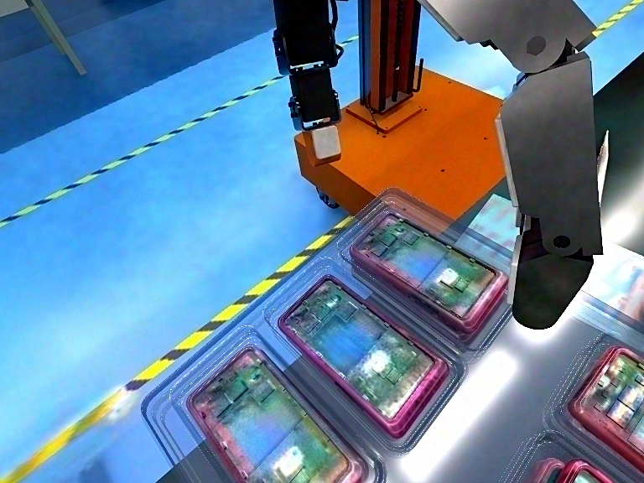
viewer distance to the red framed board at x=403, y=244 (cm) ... 32.0
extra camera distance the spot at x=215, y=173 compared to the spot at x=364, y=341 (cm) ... 128.9
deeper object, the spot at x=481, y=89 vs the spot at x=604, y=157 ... spot at x=481, y=89
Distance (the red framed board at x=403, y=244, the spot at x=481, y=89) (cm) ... 174.0
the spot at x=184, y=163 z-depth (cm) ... 162.9
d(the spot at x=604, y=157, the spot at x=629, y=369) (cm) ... 27.1
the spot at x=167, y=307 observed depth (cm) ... 117.4
